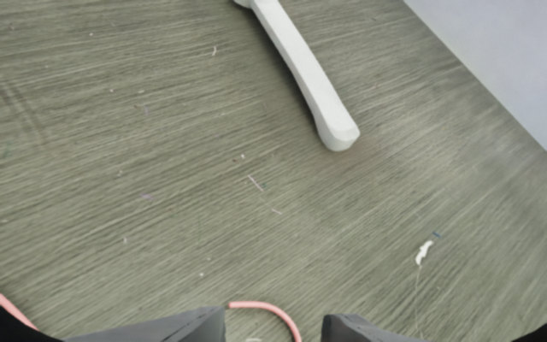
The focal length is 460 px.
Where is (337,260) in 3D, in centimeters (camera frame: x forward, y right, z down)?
(33.7, 4.7, 6.5)

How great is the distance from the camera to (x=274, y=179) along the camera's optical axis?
1.164 ft

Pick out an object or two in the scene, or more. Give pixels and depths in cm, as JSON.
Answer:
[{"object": "thin pink wire hanger", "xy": [250, 305], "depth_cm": 28.4}]

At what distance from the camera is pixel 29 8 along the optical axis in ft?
1.148

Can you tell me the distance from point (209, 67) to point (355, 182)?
0.158m

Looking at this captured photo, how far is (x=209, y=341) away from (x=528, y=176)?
0.513 metres

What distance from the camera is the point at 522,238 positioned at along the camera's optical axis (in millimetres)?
438

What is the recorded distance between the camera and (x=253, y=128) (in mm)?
375

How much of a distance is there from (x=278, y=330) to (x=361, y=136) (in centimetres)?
20.5

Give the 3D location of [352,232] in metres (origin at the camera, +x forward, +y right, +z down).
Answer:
(0.357, 0.061, 0.048)

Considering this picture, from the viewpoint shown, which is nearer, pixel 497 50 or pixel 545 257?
pixel 545 257

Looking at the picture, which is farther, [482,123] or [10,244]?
[482,123]

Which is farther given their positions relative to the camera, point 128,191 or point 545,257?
point 545,257

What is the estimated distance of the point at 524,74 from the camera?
59.5 cm

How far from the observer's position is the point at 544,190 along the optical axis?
19.71 inches

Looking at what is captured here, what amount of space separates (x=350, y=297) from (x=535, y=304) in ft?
0.613

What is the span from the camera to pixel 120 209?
0.291m

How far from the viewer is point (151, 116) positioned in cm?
34.0
